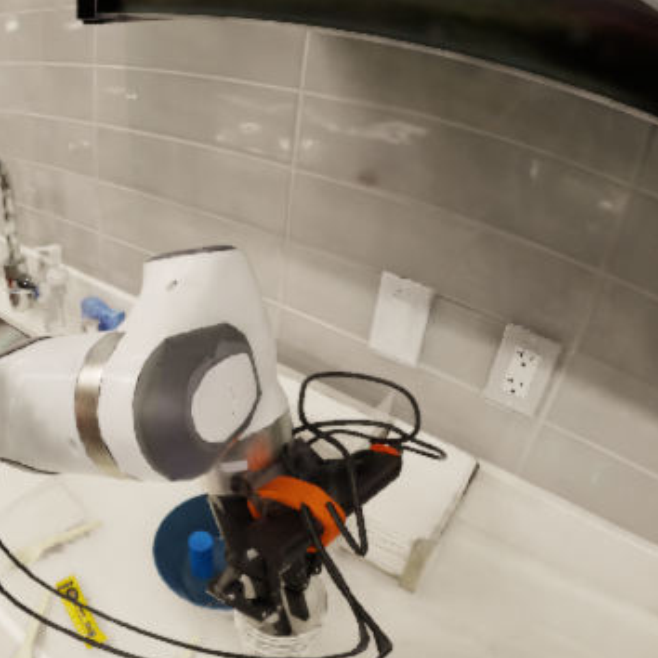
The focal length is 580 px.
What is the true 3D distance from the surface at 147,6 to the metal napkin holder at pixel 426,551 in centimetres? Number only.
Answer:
60.6
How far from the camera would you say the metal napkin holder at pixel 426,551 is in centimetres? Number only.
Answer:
63.1
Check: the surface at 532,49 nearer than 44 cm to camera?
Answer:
Yes.
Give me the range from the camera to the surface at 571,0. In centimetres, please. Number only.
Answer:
22.4
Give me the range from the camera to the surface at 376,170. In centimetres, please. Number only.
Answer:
67.8
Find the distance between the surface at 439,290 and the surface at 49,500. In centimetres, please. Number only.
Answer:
59.8
